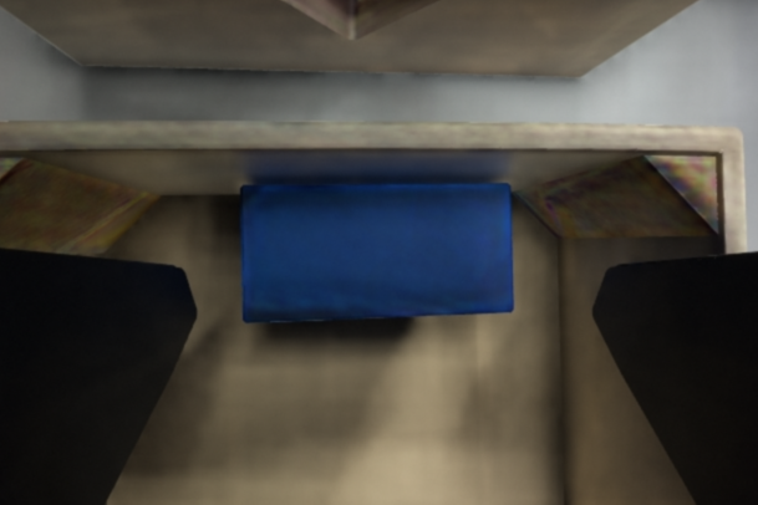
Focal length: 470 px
<question>How far must the end effector move forward until its tips are level with point column 202, row 271?</question>
<answer>approx. 1 in</answer>
<question>How far must the end effector move forward until its tips are level with point column 528, row 217?</question>
<answer>approx. 2 in</answer>
<question>How far must I translate sideways so my jaws align with point column 202, row 271?</question>
<answer>2 in to the left</answer>
<question>Sighting down the gripper, is point column 528, row 217 within 1 in of that line? (Y/N)</question>
<answer>N</answer>
<question>Is the blue block seen at column 321, row 266 on the gripper's right or left side?</question>
<answer>left</answer>
